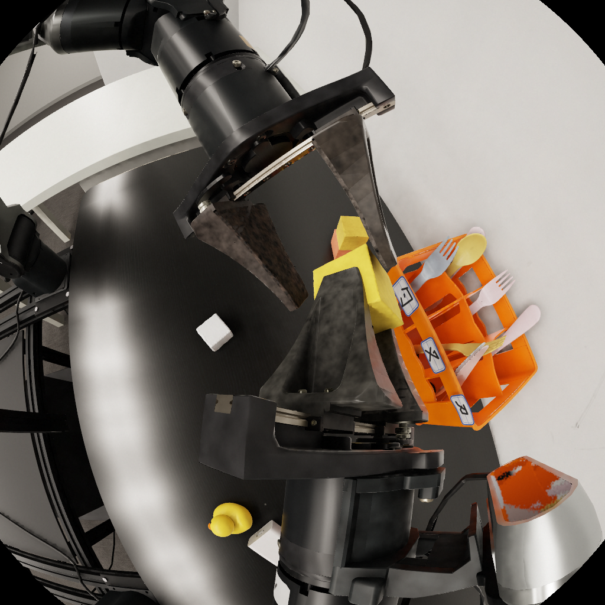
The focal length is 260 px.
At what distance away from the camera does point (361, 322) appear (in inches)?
4.05

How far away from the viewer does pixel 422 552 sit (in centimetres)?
6.9

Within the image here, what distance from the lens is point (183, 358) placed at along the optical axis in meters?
0.324

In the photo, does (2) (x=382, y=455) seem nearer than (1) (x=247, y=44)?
Yes

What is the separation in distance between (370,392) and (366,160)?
90 mm

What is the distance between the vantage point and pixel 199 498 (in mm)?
258

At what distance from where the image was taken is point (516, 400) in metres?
0.271

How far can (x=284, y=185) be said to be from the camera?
0.446 metres

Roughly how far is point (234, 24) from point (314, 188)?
57.91 inches

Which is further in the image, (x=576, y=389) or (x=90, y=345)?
(x=90, y=345)

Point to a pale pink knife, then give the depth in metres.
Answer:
(530, 313), 0.221 metres

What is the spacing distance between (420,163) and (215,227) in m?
0.345

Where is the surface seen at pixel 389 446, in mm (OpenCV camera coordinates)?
(33, 55, 88)

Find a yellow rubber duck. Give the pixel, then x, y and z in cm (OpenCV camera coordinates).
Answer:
[236, 517], at (-7.9, 25.7, 23.6)

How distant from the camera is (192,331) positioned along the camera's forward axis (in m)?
0.338

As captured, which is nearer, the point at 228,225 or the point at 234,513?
the point at 228,225

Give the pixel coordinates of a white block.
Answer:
(214, 331)

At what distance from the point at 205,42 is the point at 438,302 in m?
0.396

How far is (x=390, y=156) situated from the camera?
0.387 metres

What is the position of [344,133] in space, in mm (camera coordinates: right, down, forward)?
(17, -68, 91)

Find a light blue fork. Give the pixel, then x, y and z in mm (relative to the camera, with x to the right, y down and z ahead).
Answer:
[438, 260], at (155, -48, 273)
